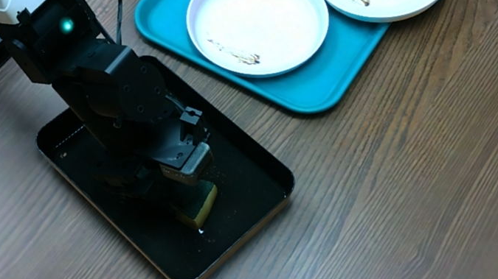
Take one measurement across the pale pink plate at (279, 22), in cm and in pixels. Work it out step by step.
Physical size: about 18.5 cm
Opposite edges: (186, 21), (328, 21)
Apparent size = 328 - 186 = 142 px
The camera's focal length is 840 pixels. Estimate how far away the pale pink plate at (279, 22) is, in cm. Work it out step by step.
Depth = focal length * physical size / apparent size = 840 * 18.5 / 142 = 109.4 cm
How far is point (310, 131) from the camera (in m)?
1.026
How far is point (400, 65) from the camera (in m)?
1.076
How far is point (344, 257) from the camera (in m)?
0.938
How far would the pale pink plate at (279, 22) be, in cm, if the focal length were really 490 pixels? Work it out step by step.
Depth = focal length * physical size / apparent size = 490 * 18.5 / 142 = 63.8 cm
